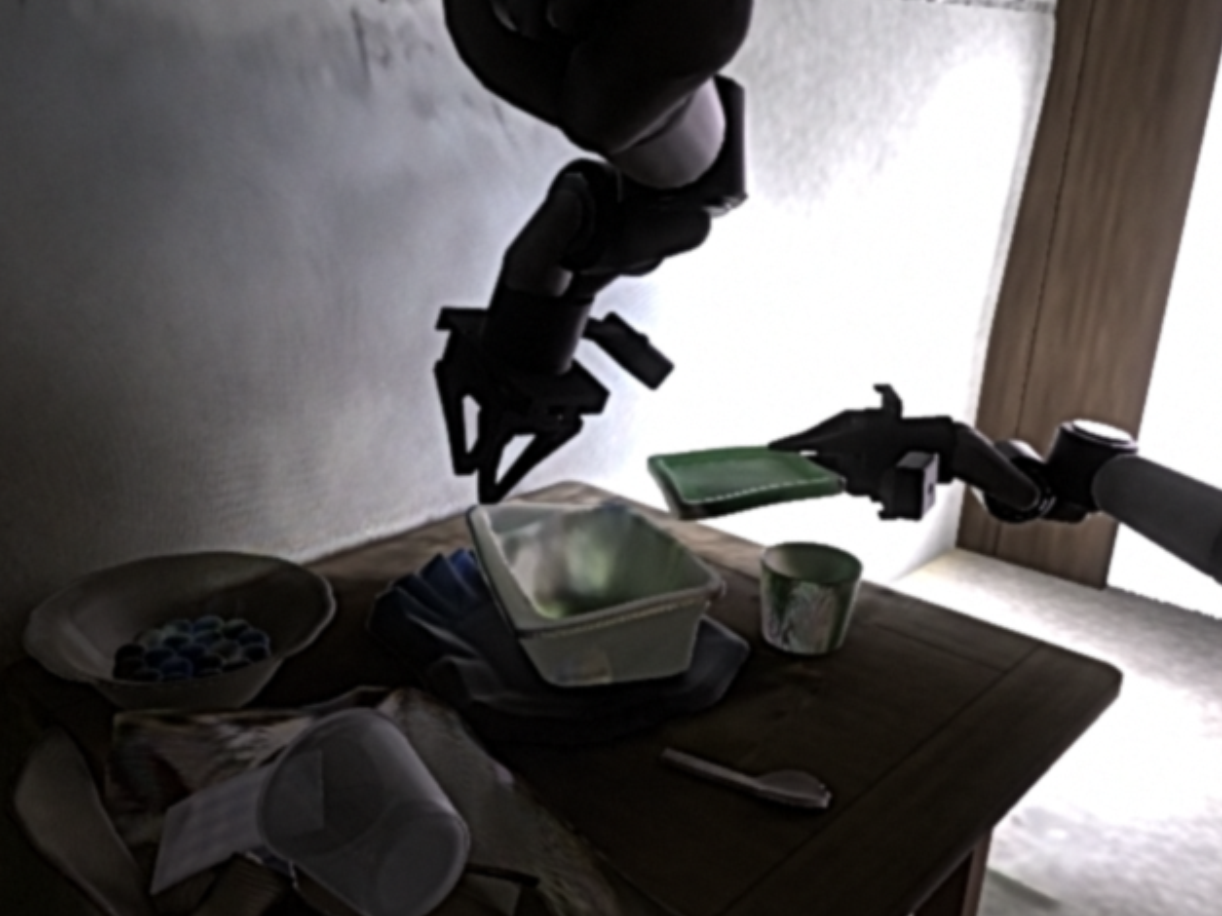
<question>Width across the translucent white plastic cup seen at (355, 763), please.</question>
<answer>73 mm.</answer>
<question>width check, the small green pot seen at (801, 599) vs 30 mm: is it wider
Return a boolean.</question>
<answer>True</answer>
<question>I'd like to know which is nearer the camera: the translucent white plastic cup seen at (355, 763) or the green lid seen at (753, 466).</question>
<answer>The translucent white plastic cup.</answer>
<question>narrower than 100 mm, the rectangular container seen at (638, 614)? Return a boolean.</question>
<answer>False</answer>
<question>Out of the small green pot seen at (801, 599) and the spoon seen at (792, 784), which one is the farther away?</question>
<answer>The small green pot.</answer>
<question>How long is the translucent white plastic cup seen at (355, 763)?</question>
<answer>103 mm.</answer>
